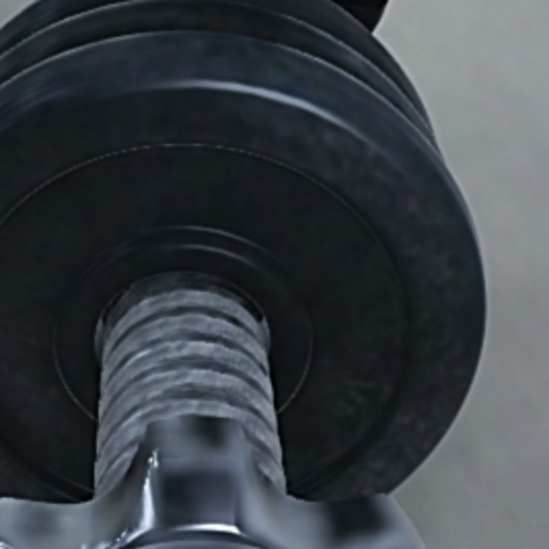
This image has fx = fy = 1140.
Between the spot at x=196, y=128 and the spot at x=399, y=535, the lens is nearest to the spot at x=399, y=535.
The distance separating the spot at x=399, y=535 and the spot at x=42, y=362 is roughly 76 mm.
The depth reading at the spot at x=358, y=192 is 159 mm.
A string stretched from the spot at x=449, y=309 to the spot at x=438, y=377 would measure 12 mm.
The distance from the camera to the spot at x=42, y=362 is 173 mm.
